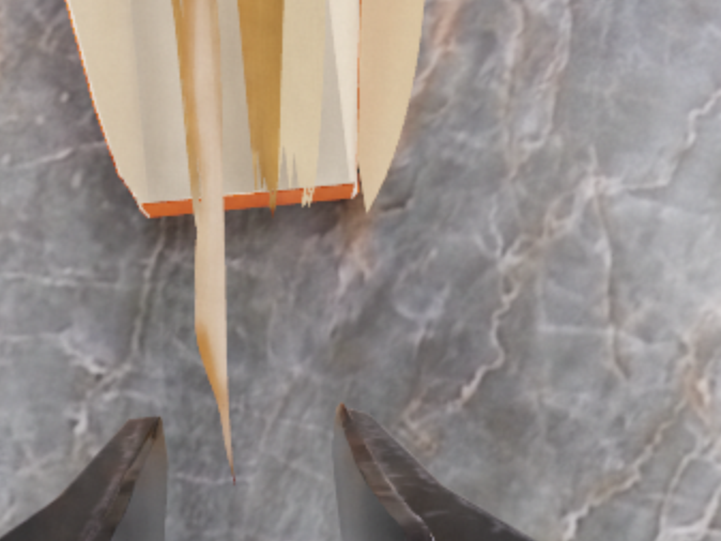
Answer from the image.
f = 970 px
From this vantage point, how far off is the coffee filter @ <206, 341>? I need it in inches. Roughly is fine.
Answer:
around 5 in
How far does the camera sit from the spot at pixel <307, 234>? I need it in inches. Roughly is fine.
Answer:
around 9 in
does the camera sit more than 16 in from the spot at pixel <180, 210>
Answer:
nope
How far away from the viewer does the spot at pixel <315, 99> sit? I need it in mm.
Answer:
around 187 mm
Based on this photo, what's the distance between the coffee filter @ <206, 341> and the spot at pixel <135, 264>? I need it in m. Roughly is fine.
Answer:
around 0.09 m
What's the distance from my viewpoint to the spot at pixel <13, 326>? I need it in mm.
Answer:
around 214 mm
